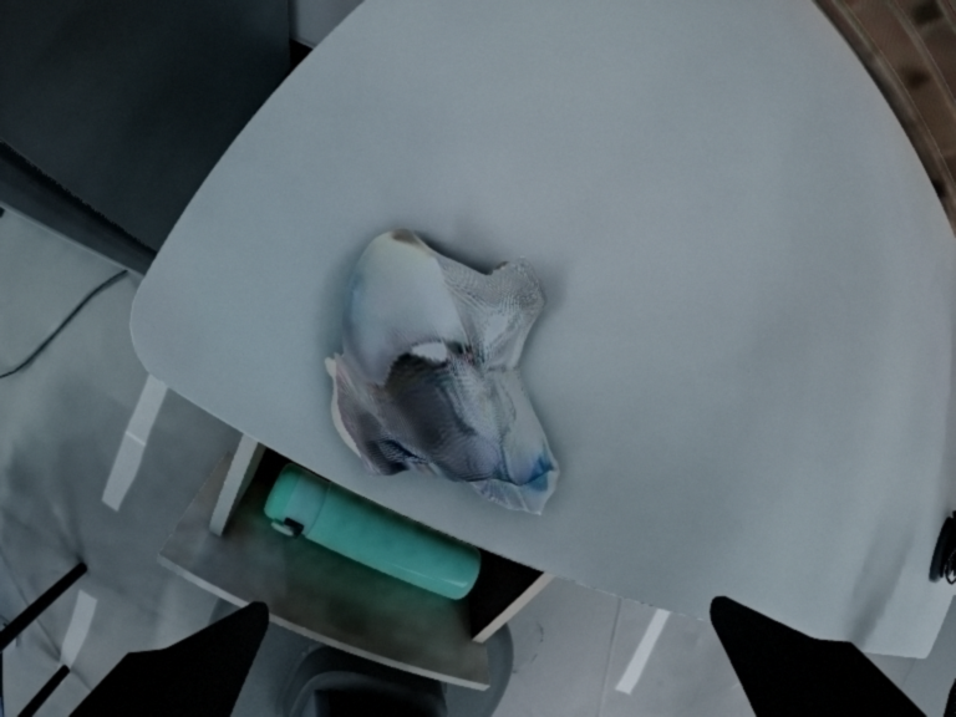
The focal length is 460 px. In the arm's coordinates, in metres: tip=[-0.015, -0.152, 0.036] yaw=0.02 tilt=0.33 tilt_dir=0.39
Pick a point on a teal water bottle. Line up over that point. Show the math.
Teal water bottle: at (391, 550)
Going straight down, the gripper lands at: (424, 504)
Error right in the picture ≈ 0.012 m (measured in the arm's xy plane; from this camera angle, the point appears left of the landing spot)
Error up in the picture ≈ -0.128 m
Picture right, in the arm's axes = (cos(yaw), sin(yaw)) = (cos(0.02), sin(0.02)) = (1.000, 0.020)
Picture up, in the arm's axes = (-sin(yaw), cos(yaw)) = (-0.020, 1.000)
Move = error right * picture right + error up * picture up = 0.012 * (1.000, 0.020) + (-0.128) * (-0.020, 1.000) = (0.015, -0.128) m
Goal = tip + move = (-0.015, -0.152) + (0.015, -0.128) = (0.000, -0.280) m
Length of the move = sqrt(0.015^2 + (-0.128)^2) = 0.129 m
Lined up to begin with (within 0.02 m)? 0.129 >= 0.02, so no
